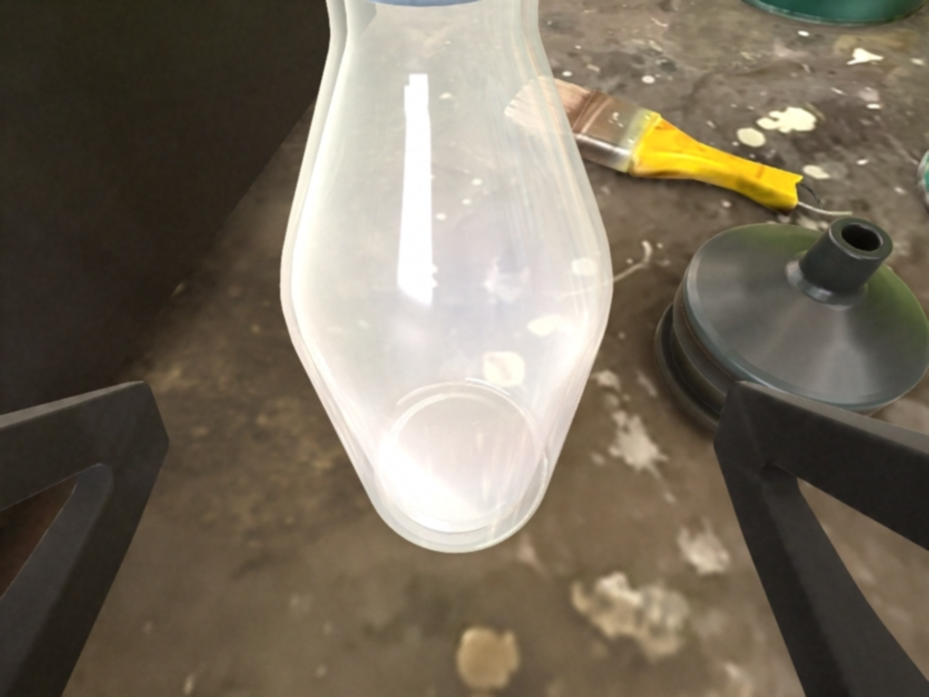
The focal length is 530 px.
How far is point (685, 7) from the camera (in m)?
0.411
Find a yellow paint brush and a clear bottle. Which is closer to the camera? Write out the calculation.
Yellow paint brush: at (639, 136), depth ≈ 29.6 cm
Clear bottle: at (427, 204), depth ≈ 7.0 cm
Compare the depths: 7.0 < 29.6
Closer to the camera: clear bottle
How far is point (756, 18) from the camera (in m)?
0.401
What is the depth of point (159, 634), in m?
0.173
